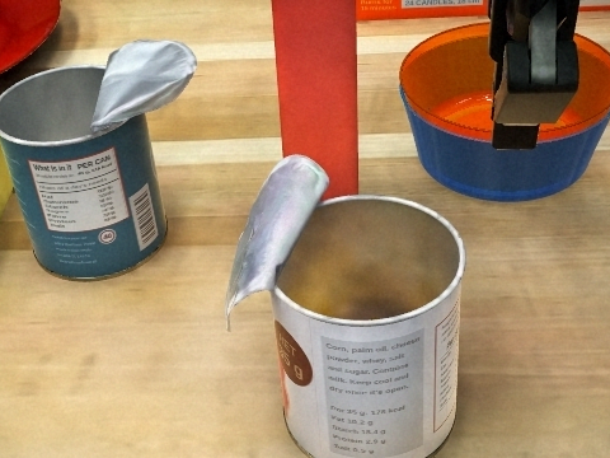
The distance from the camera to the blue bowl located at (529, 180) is 0.49 m.
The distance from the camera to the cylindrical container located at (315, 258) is 0.39 m.
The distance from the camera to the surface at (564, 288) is 0.46 m.
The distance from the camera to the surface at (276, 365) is 0.43 m.
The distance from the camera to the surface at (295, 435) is 0.39 m.
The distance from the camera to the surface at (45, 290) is 0.48 m.
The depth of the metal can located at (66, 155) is 0.43 m.
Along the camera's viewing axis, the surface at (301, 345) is 0.34 m out.
